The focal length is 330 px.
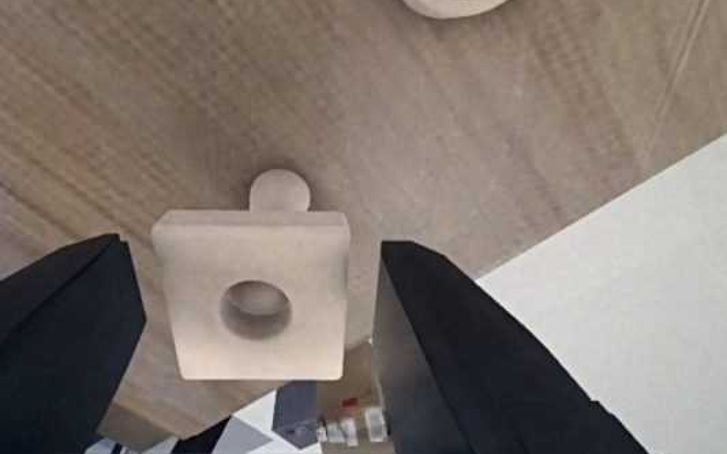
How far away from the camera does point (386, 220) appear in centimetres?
14.5

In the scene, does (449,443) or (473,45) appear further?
(473,45)

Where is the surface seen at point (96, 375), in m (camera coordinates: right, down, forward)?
(-0.045, 0.025, 0.049)

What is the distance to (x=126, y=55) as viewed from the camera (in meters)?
0.096

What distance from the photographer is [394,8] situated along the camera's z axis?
104mm

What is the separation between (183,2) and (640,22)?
14.6cm

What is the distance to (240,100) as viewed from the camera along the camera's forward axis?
0.110 meters

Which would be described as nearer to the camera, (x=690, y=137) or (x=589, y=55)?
(x=589, y=55)

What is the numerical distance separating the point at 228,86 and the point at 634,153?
0.154 meters

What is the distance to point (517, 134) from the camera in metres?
0.133

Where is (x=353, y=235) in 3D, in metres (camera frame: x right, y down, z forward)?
(-0.007, 0.003, 0.147)

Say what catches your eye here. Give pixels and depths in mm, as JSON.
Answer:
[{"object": "wooden square plate", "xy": [248, 250], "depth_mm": 68}]

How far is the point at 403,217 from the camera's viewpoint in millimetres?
146

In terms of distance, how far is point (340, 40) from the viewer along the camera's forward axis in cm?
10.6

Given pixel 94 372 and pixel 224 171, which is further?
pixel 224 171

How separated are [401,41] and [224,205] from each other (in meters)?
0.091

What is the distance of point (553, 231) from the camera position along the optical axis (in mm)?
159
